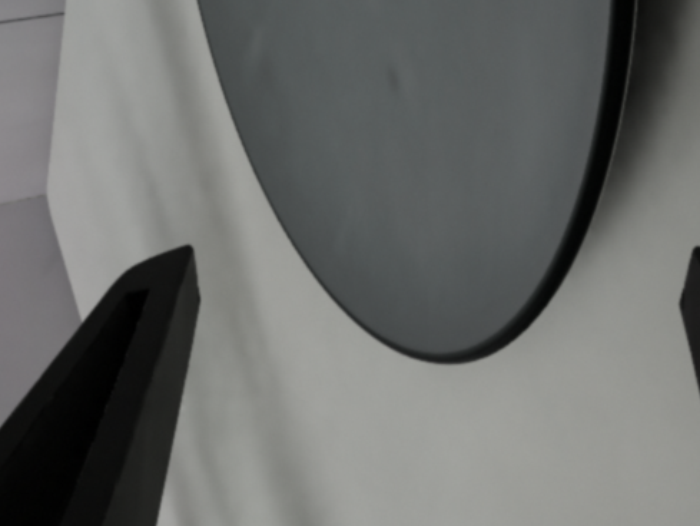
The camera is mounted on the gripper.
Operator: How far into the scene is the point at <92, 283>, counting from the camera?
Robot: 35.3 in
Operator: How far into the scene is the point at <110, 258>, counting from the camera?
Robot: 30.5 in
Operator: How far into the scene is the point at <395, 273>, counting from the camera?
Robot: 10.9 in
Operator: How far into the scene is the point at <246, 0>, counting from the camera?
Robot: 13.0 in
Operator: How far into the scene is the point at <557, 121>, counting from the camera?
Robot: 7.6 in
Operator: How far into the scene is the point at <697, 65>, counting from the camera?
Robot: 6.9 in
